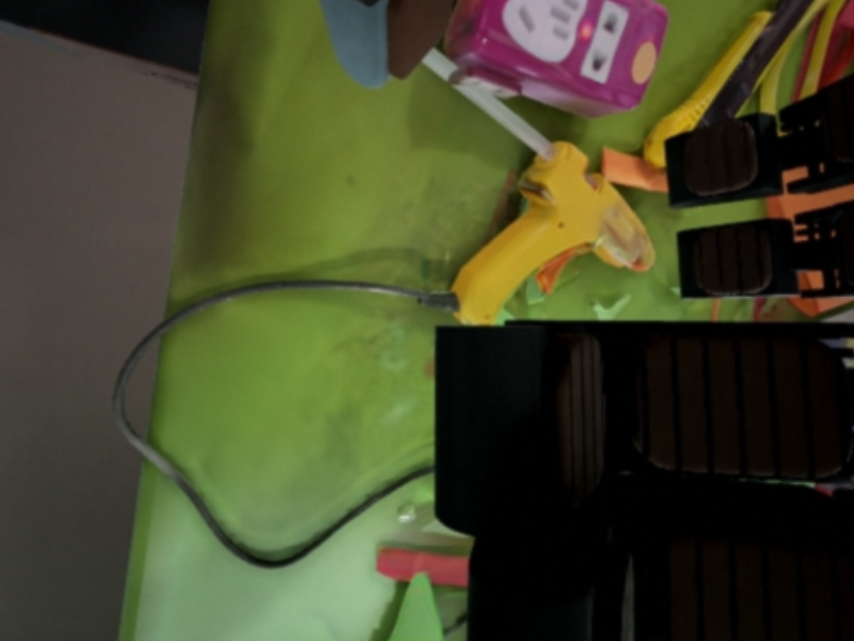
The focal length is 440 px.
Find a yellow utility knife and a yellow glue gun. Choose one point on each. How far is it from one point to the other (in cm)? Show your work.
Yellow utility knife: at (773, 33), depth ~ 26.6 cm
Yellow glue gun: at (604, 220), depth ~ 25.0 cm
Gap across the image ~ 15.7 cm
Depth gap = 26.6 - 25.0 = 1.6 cm
Total distance = sqrt(gap across the image**2 + depth gap**2) = sqrt(15.7**2 + 1.6**2) = 15.8 cm
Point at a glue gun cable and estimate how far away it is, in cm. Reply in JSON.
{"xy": [190, 309], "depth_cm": 20.5}
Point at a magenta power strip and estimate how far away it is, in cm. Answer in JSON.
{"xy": [573, 7], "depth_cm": 19.6}
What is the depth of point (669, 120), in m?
0.260
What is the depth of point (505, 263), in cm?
23.6
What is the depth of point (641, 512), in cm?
5.8
